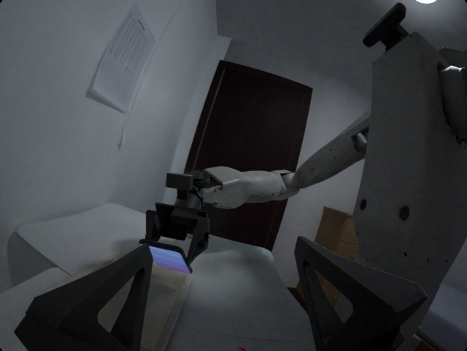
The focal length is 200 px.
In the pointing direction, the distance still to close between the jaws and the point at x=182, y=183 is 21.0 cm.
From the end effector fingertips to the point at x=427, y=224 it is 33.6 cm.
The approach-axis offset between the TCP and the point at x=373, y=175 is 21.9 cm.
